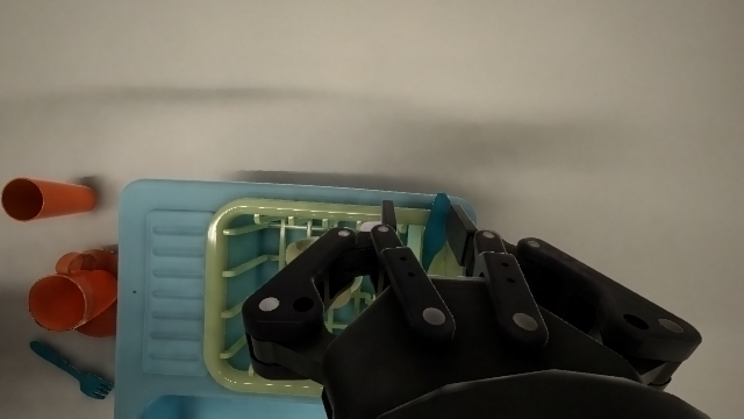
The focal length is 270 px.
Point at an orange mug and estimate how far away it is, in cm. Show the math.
Pixel: (54, 311)
Opposite edges: (51, 274), (92, 318)
Size in pixels = sqrt((92 - 51)^2 + (318 - 274)^2) = 60 px
Actual size: about 5.9 cm
Distance from the camera = focal length * actual size / size in pixels = 270 * 5.9 / 60 = 26.6 cm
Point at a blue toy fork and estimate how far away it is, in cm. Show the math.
Pixel: (88, 386)
Opposite edges: (31, 349), (106, 394)
Size in pixels = sqrt((106 - 31)^2 + (394 - 349)^2) = 87 px
Actual size: about 10.0 cm
Distance from the camera = focal length * actual size / size in pixels = 270 * 10.0 / 87 = 31.0 cm
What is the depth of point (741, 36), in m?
0.285
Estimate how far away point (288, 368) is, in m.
0.079
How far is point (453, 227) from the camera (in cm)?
15.5
